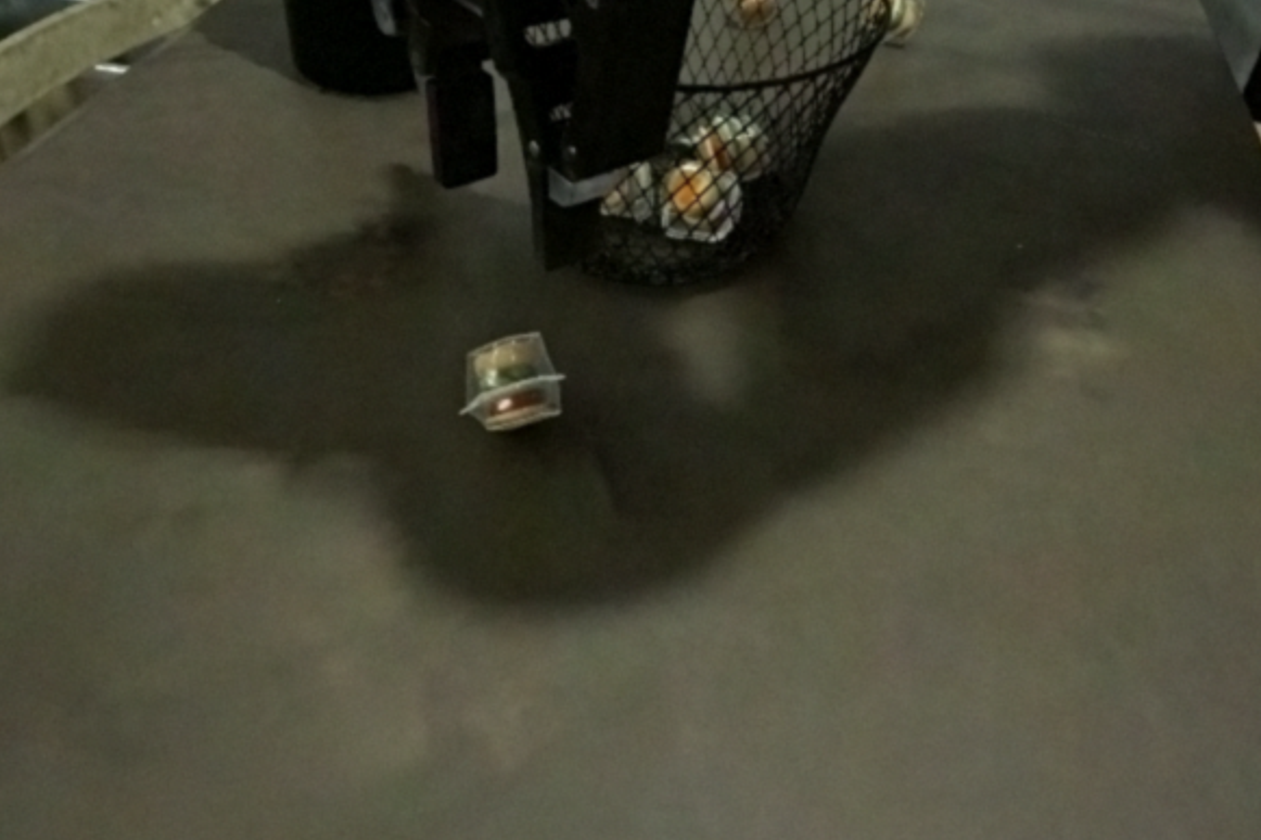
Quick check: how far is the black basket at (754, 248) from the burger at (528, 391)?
15.8 centimeters
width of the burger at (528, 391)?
3.4 centimeters
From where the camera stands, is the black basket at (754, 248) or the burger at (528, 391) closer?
The burger
